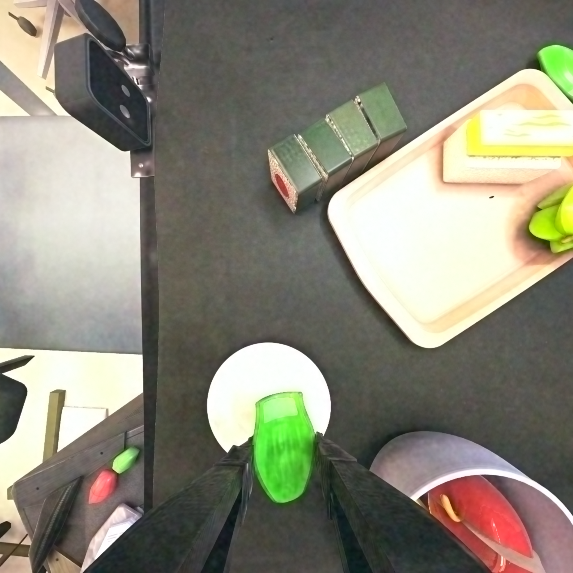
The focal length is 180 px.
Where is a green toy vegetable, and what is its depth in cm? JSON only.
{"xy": [292, 465], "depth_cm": 10.3}
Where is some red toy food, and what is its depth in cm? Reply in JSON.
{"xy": [458, 497], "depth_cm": 12.1}
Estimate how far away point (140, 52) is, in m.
0.160
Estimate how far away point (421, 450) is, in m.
0.120
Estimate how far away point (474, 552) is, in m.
0.109
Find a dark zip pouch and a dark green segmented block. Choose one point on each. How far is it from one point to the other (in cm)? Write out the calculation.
Dark zip pouch: at (48, 521), depth ~ 31.5 cm
Dark green segmented block: at (294, 164), depth ~ 12.4 cm
Difference in the image plane ~ 64.1 cm
Depth difference = 31.5 - 12.4 = 19.1 cm
Straight-line distance = sqrt(difference in the image plane**2 + depth difference**2) = sqrt(64.1**2 + 19.1**2) = 66.9 cm
